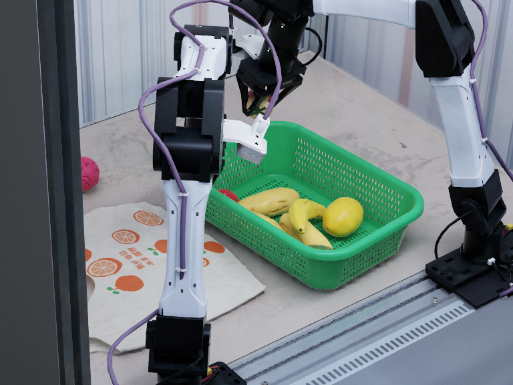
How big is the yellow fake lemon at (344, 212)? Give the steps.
Physical size ≈ 7.3 cm
Edges: (333, 235), (352, 198)
Size in the image = √((352 - 333)² + (235 - 198)²) = 42 px
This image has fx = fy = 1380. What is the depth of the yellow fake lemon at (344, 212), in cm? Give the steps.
Distance from the camera = focal length × physical size / size in the image = 1380 × 7.3 / 42 = 239.9 cm
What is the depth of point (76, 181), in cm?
128.7
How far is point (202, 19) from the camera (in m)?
2.758
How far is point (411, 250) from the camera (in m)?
2.328
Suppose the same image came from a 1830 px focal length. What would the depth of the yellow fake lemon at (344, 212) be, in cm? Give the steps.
Distance from the camera = focal length × physical size / size in the image = 1830 × 7.3 / 42 = 318.1 cm
